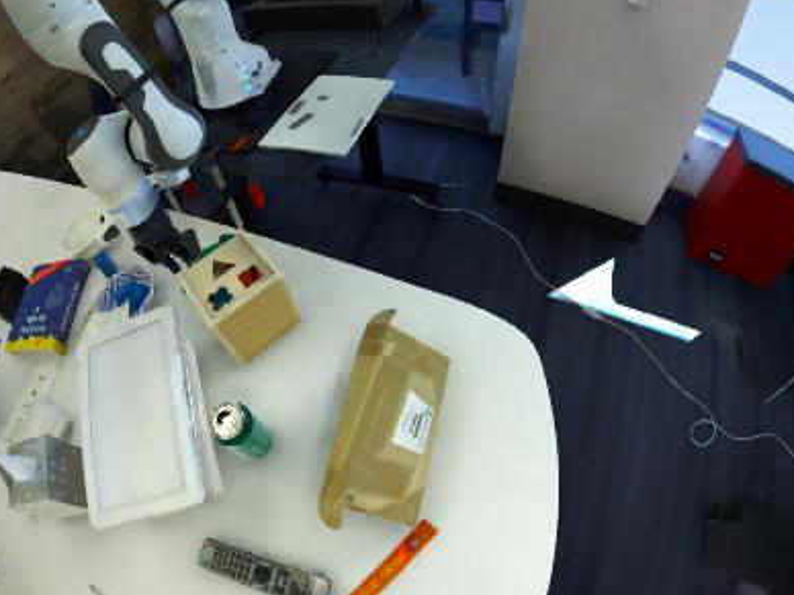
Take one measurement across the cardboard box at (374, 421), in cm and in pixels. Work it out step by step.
Physical span: about 13.6 cm
Endpoints: (341, 413), (433, 436)
Span in the image = sqrt((433 - 341)^2 + (436 - 413)^2) = 95 px
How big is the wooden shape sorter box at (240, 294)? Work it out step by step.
Physical span: about 19.0 cm
Endpoints: (210, 253), (276, 341)
Span in the image = sqrt((276 - 210)^2 + (341 - 253)^2) = 110 px
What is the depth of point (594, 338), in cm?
151.6
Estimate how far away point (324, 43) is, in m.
1.043
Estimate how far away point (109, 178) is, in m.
0.518
